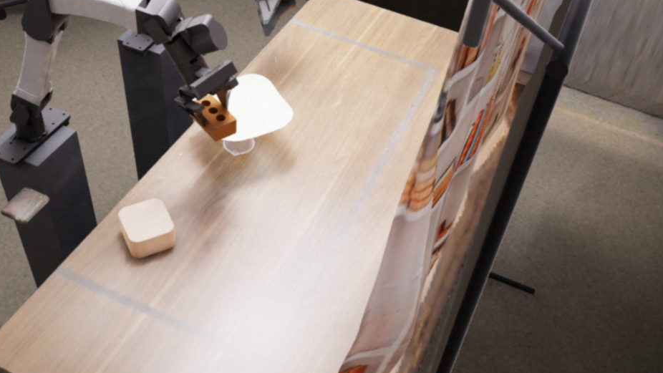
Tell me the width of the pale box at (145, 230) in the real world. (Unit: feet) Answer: around 0.3 ft
